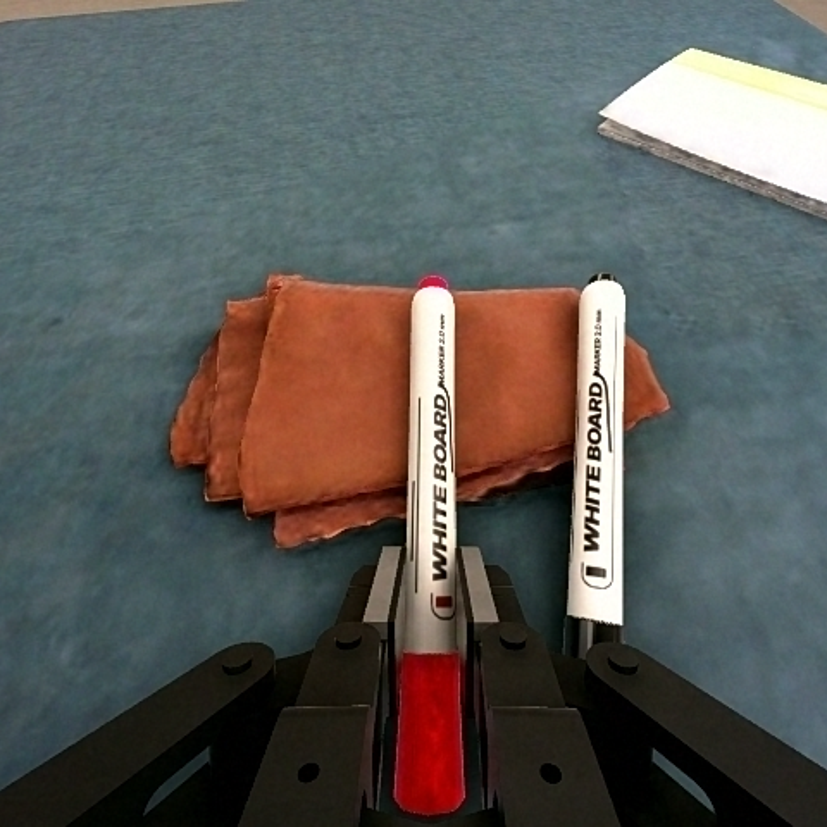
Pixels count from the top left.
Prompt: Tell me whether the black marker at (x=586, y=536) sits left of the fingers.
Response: Nope.

